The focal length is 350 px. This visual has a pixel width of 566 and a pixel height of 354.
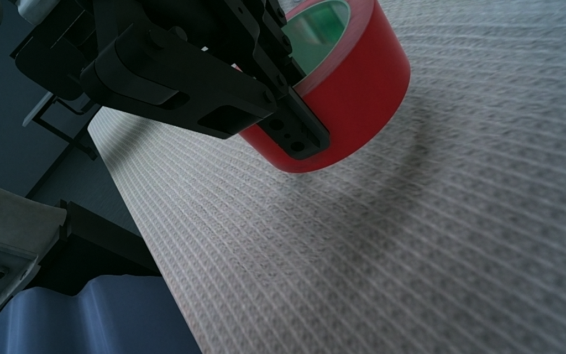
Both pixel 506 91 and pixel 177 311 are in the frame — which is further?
pixel 177 311

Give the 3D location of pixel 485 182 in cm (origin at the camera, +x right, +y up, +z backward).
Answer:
(9.6, -0.3, -16.6)

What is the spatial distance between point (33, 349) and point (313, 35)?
15.44 inches

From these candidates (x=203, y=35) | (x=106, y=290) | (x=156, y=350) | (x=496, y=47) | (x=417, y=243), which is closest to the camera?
(x=203, y=35)

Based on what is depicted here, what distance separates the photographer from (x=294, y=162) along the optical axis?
0.192 metres

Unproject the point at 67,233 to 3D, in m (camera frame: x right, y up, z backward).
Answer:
(-0.339, -0.088, -0.547)

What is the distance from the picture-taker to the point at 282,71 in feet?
0.542

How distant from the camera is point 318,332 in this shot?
0.177 m

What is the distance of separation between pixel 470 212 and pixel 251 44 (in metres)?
0.123

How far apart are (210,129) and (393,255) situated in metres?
0.111

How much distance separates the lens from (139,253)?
0.655 meters

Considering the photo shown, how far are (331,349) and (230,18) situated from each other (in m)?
0.151

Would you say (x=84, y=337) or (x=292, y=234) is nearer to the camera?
(x=292, y=234)

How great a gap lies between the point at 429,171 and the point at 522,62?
7.8cm

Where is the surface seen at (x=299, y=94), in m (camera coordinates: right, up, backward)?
(0.007, 0.038, -0.159)

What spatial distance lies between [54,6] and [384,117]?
482 mm

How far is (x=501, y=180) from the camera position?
0.161 metres

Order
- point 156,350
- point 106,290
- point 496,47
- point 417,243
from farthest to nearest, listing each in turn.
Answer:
point 106,290 → point 156,350 → point 496,47 → point 417,243

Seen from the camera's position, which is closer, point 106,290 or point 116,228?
point 106,290

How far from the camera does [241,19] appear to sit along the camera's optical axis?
4.73 inches

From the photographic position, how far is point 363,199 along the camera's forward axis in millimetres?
206

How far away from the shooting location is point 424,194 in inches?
7.19

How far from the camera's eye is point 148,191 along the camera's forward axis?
42.5 centimetres
